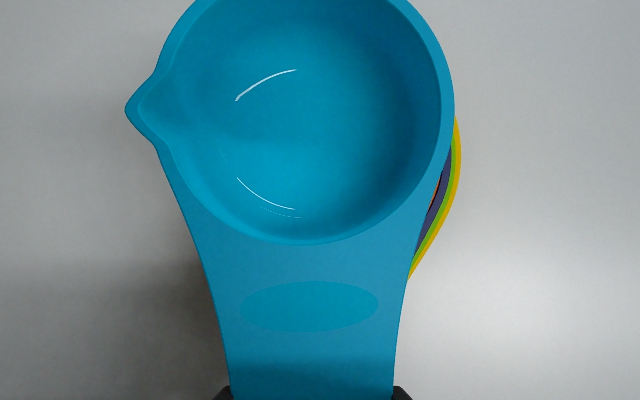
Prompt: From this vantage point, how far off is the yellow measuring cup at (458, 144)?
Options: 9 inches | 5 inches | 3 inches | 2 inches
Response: 5 inches

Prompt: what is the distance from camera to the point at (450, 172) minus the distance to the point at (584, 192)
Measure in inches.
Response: -2 inches.

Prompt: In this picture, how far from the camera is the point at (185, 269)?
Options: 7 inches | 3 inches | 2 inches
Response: 7 inches

